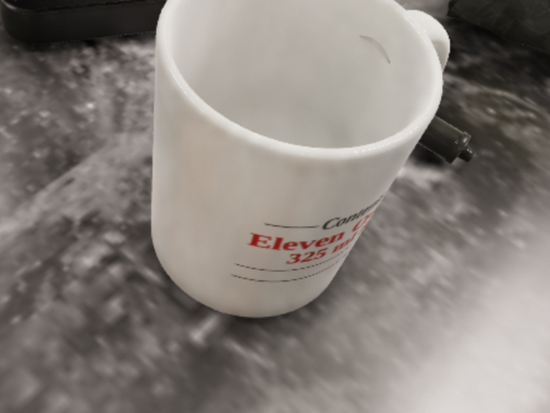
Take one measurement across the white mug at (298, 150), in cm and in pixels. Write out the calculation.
Actual size ≈ 7.2 cm
Edges: (155, 77), (384, 194)
Size in the image = sqrt((384 - 155)^2 + (194 - 77)^2) = 257 px
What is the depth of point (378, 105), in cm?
20.0
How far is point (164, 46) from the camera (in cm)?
15.4
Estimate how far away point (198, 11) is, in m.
0.180
